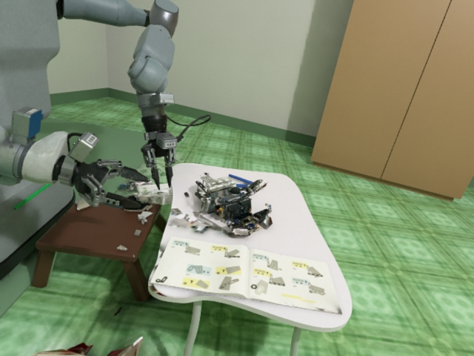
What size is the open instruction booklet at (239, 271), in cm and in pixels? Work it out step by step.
Real span ≈ 35.5 cm
Opposite edges: (161, 258), (333, 287)
Span in the image = √((333 − 161)² + (287 − 258)²) = 174 px
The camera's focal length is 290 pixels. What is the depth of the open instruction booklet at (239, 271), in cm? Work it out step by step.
Depth = focal length × real span ÷ span in the image = 290 × 35.5 ÷ 174 = 59.2 cm
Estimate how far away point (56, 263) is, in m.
0.880
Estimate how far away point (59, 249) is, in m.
0.729
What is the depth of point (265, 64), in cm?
226.0
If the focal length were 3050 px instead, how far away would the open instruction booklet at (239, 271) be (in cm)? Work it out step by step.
Depth = focal length × real span ÷ span in the image = 3050 × 35.5 ÷ 174 = 622.3 cm
